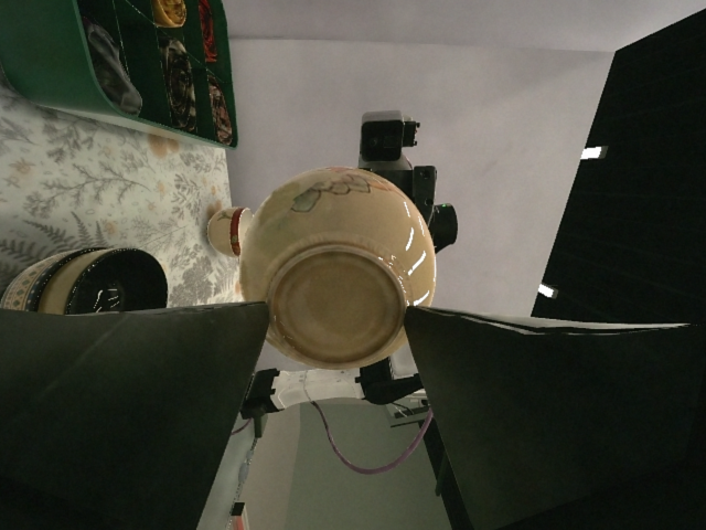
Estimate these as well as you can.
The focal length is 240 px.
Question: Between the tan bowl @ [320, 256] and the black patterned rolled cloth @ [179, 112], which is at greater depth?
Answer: the black patterned rolled cloth

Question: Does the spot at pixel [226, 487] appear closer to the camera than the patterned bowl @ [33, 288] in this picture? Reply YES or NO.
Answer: NO

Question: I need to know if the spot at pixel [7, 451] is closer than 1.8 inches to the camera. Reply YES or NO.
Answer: YES

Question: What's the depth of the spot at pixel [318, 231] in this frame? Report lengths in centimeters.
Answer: 9.3 centimeters

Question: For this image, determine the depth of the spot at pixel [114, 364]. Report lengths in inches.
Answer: 1.3 inches

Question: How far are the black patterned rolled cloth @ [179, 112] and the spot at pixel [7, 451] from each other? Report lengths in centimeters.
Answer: 44.4 centimeters

